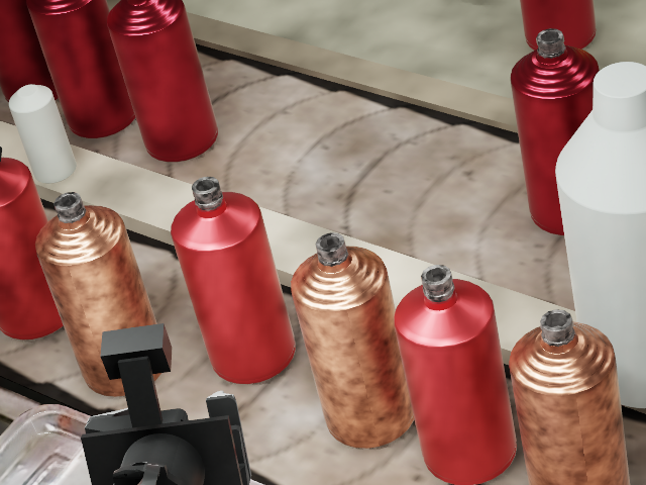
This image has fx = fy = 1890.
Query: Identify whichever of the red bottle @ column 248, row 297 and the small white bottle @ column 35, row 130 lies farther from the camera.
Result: the small white bottle
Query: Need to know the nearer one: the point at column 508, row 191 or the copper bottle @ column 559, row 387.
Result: the copper bottle @ column 559, row 387
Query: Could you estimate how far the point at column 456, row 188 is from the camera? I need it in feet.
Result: 6.1 feet
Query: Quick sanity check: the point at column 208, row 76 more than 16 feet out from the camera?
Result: nope
